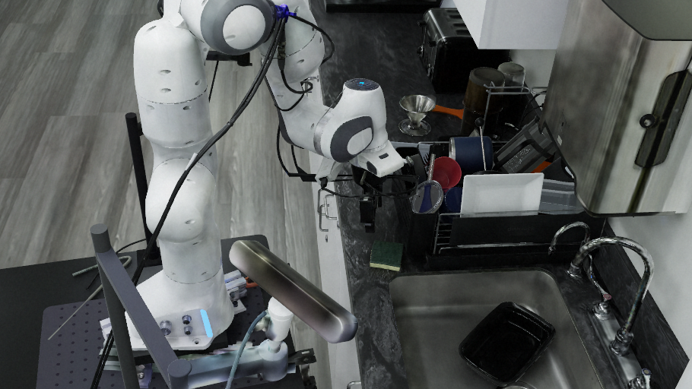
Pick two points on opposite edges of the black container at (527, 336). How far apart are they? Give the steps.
Actual span ≈ 15.7 cm
Edges: (482, 320), (532, 364)
Span in the image = √((532 - 482)² + (364 - 320)²) = 67 px
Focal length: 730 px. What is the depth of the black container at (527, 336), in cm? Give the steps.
Depth = focal length · actual span / span in the image = 730 · 15.7 / 67 = 171.1 cm
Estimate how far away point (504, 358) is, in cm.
168.4
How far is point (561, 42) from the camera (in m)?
1.460
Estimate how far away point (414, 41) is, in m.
2.645
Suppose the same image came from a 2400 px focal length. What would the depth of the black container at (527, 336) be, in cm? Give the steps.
Depth = focal length · actual span / span in the image = 2400 · 15.7 / 67 = 562.4 cm
